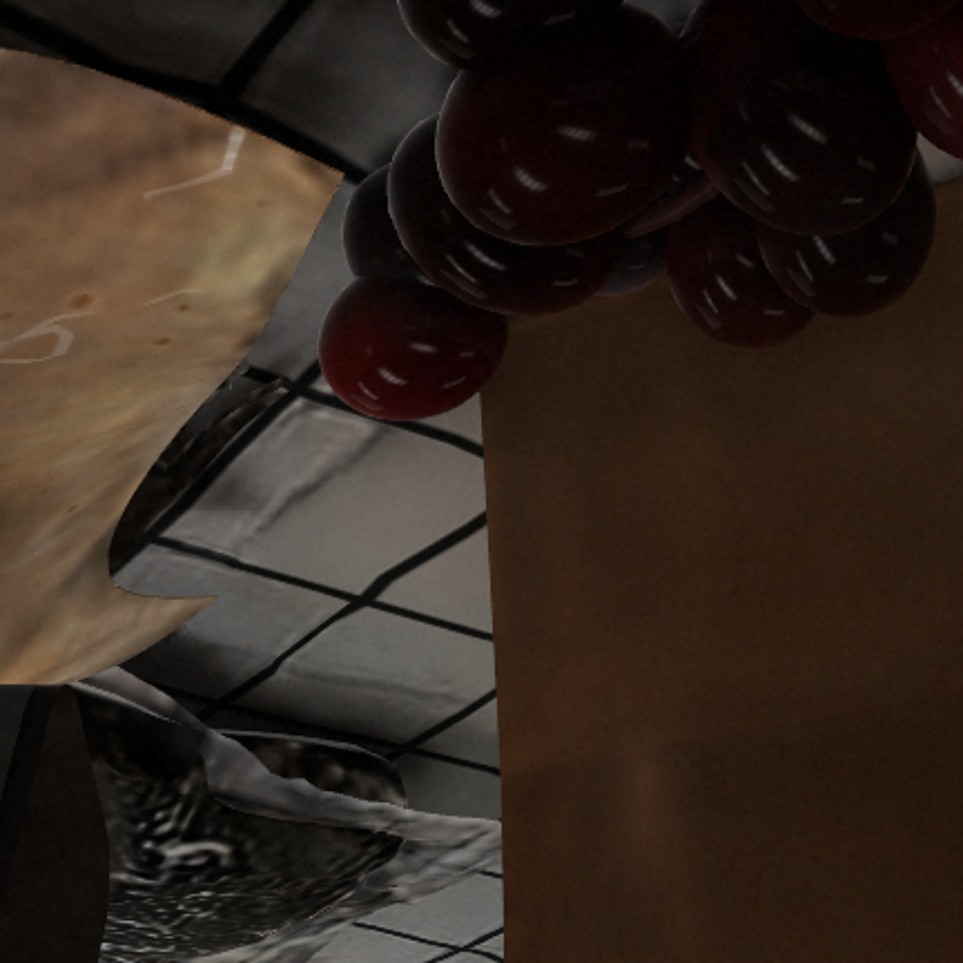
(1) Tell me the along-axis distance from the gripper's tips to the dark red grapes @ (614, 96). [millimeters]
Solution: 65 mm
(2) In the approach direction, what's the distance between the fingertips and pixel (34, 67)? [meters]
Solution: 0.076 m
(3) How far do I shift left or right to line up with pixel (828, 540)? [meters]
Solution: right by 0.024 m
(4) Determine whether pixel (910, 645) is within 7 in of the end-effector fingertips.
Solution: yes
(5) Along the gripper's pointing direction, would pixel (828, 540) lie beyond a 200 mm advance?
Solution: no
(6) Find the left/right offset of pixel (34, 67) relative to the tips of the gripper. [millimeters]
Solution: left by 53 mm
